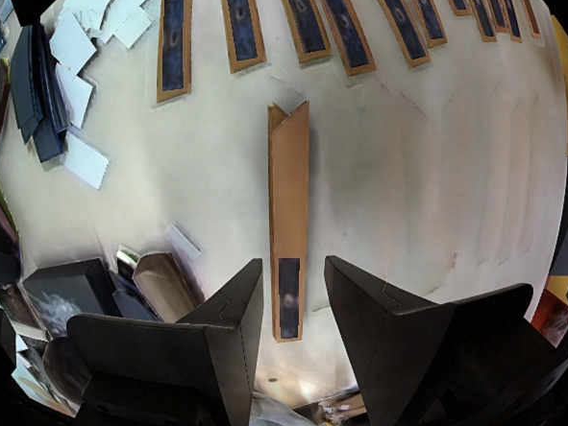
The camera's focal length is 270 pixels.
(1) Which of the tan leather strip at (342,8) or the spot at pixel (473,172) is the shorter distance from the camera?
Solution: the tan leather strip at (342,8)
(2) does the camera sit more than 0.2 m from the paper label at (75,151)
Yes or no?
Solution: no
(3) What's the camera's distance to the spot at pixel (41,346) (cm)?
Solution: about 15.3 cm
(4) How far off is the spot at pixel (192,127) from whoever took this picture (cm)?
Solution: about 12.2 cm
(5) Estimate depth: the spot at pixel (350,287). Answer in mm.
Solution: about 81 mm
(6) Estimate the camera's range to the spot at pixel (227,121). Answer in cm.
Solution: about 12.3 cm
